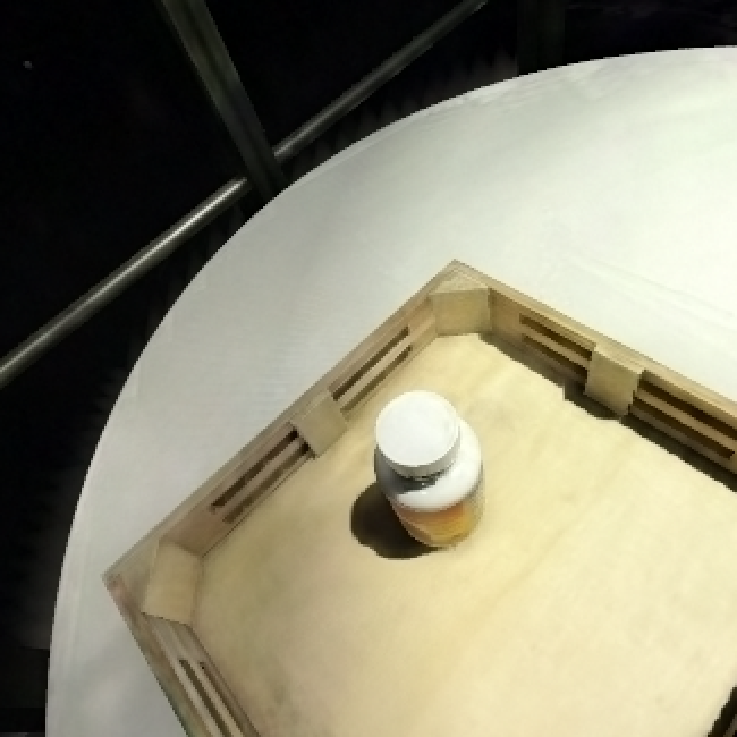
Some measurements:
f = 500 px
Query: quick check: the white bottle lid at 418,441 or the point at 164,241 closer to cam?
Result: The white bottle lid at 418,441.
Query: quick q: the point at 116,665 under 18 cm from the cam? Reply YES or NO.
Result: NO.
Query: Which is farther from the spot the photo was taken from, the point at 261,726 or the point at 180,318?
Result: The point at 180,318.
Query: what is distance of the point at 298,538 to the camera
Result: 31.9 cm.
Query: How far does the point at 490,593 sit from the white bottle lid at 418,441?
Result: 11.4 cm.
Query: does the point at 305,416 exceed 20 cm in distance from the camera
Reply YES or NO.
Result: YES.
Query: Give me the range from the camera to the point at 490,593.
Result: 27.1 cm.
